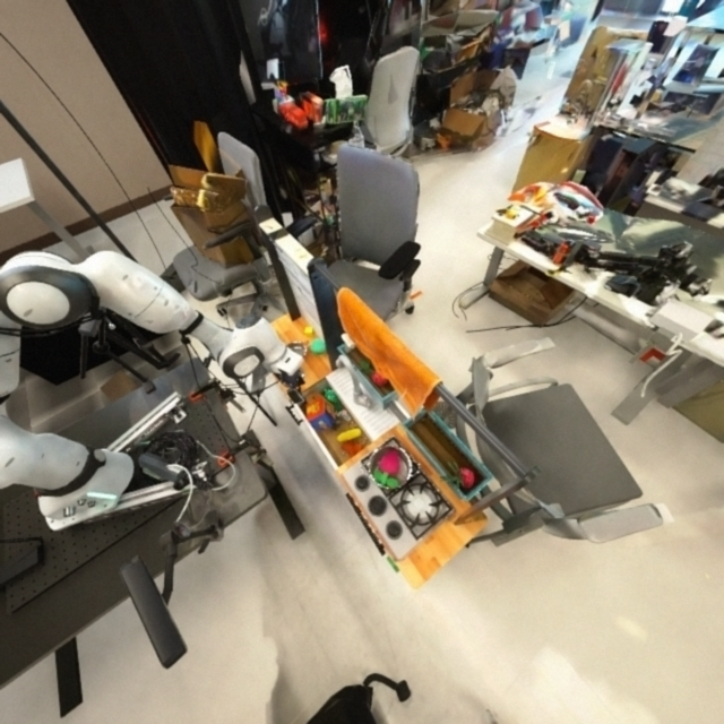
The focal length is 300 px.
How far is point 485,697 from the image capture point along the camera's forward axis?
42.76 inches

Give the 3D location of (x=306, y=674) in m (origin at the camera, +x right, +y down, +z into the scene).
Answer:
(-0.214, 1.197, 1.155)

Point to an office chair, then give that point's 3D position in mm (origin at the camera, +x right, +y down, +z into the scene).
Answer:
[364, 182], at (13, -812, 1367)

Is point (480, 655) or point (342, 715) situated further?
point (480, 655)

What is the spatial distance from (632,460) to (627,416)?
8.72 inches

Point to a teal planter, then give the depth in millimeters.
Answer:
(448, 447), 879 millimeters

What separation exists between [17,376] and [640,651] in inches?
80.90

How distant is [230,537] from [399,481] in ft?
3.303

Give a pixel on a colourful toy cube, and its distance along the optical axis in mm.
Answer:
(324,410), 1090 mm

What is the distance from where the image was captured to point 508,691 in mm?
1089

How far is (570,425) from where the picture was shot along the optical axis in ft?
3.726

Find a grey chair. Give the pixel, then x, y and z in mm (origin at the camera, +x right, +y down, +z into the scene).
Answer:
(535, 417), at (669, 216, 1163)

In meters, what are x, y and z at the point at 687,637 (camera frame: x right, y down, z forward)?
(1.215, 1.029, 1.128)

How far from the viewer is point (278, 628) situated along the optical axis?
123.6cm

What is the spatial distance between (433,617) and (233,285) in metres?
1.824

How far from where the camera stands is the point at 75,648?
1.245 metres

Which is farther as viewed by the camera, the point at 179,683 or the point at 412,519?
the point at 179,683

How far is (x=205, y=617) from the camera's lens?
1.275 metres

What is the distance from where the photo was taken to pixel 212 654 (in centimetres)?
120.9

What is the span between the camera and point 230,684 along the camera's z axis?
1.157 metres
